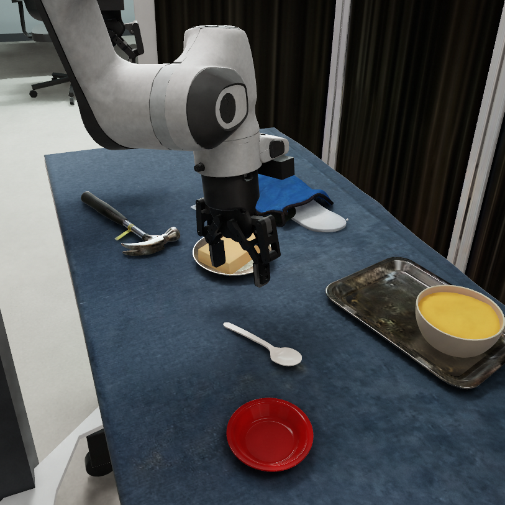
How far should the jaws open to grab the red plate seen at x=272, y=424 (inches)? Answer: 3.8 inches.
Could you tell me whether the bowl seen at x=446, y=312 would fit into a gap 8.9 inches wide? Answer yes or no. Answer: Yes.
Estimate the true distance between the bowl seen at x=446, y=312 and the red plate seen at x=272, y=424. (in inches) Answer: 11.6 inches.
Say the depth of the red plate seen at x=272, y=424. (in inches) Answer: 25.0 inches.
